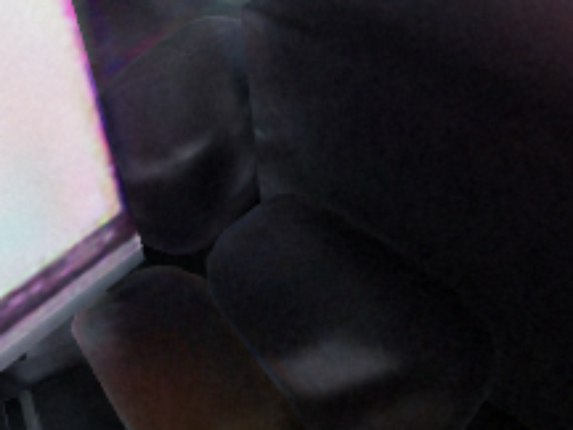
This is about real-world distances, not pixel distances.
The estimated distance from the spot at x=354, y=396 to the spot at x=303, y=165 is 8.4 cm.
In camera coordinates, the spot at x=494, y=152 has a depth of 16.2 cm.
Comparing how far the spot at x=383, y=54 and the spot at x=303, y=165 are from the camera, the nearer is the spot at x=383, y=54.
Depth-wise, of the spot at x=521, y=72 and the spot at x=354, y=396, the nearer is the spot at x=521, y=72.
